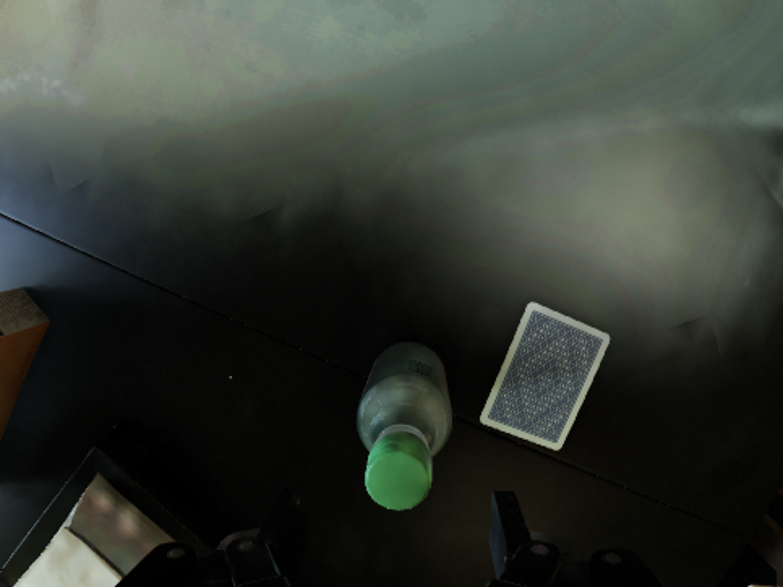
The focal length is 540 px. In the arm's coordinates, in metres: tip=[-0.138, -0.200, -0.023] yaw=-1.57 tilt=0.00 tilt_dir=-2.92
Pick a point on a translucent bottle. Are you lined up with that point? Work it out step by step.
Translucent bottle: at (399, 370)
Spot straight below the gripper: (400, 489)
Gap right in the image ≈ -0.003 m
Gap up in the image ≈ 0.027 m
Image right, in the arm's axes = (cos(yaw), sin(yaw)) = (cos(-1.57), sin(-1.57)) = (0.001, -1.000)
Image up, in the arm's axes = (-sin(yaw), cos(yaw)) = (1.000, 0.001)
Move = gap right × image right + gap up × image up = -0.003 × (0.001, -1.000) + 0.027 × (1.000, 0.001) = (0.027, 0.003) m
Target = tip + move = (-0.138, -0.200) + (0.027, 0.003) = (-0.111, -0.197) m
Length of the move = √(0.027² + 0.003²) = 0.027 m
Lined up (within 0.02 m)? 0.027 ≥ 0.02, so no
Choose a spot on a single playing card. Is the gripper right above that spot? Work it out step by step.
Single playing card: at (540, 354)
Spot straight below the gripper: (400, 489)
Gap right in the image ≈ 0.087 m
Gap up in the image ≈ 0.018 m
Image right, in the arm's axes = (cos(yaw), sin(yaw)) = (cos(-1.57), sin(-1.57)) = (0.001, -1.000)
Image up, in the arm's axes = (-sin(yaw), cos(yaw)) = (1.000, 0.001)
Move = gap right × image right + gap up × image up = 0.087 × (0.001, -1.000) + 0.018 × (1.000, 0.001) = (0.018, -0.087) m
Target = tip + move = (-0.138, -0.200) + (0.018, -0.087) = (-0.120, -0.287) m
Length of the move = √(0.018² + (-0.087)²) = 0.089 m
Lined up (within 0.02 m)? 0.089 ≥ 0.02, so no
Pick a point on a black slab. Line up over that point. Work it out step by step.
Black slab: at (167, 500)
Spot straight below the gripper: (400, 489)
Gap right in the image ≈ -0.175 m
Gap up in the image ≈ -0.082 m
Image right, in the arm's axes = (cos(yaw), sin(yaw)) = (cos(-1.57), sin(-1.57)) = (0.001, -1.000)
Image up, in the arm's axes = (-sin(yaw), cos(yaw)) = (1.000, 0.001)
Move = gap right × image right + gap up × image up = -0.175 × (0.001, -1.000) + (-0.082) × (1.000, 0.001) = (-0.082, 0.175) m
Target = tip + move = (-0.138, -0.200) + (-0.082, 0.175) = (-0.220, -0.025) m
Length of the move = √((-0.082)² + 0.175²) = 0.193 m
Lined up before the move (within 0.02 m)? 0.193 ≥ 0.02, so no
